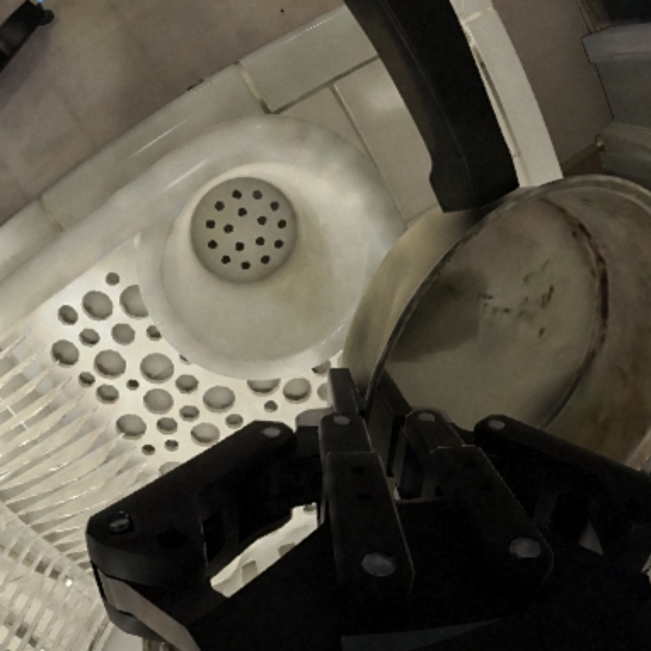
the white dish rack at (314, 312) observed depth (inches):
10
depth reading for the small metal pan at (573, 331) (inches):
9
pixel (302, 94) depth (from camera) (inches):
12
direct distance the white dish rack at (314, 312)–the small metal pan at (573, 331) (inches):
5
